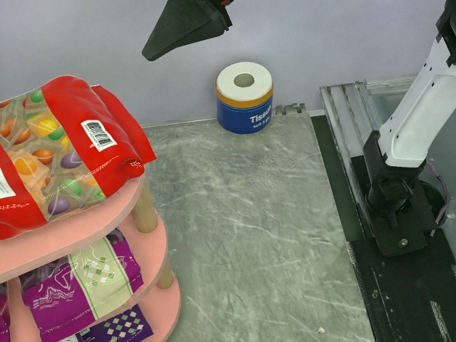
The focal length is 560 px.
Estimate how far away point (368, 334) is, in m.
0.82
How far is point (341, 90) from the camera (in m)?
1.11
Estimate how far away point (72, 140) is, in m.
0.52
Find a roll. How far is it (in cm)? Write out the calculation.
Position in the image: (234, 89)
Edge pixels: (244, 62), (244, 134)
Size in pixels = 134 - 62 = 72 px
Actual size: about 13.4 cm
Distance from the camera = focal length * actual size / size in pixels = 560 * 13.4 / 72 = 104.2 cm
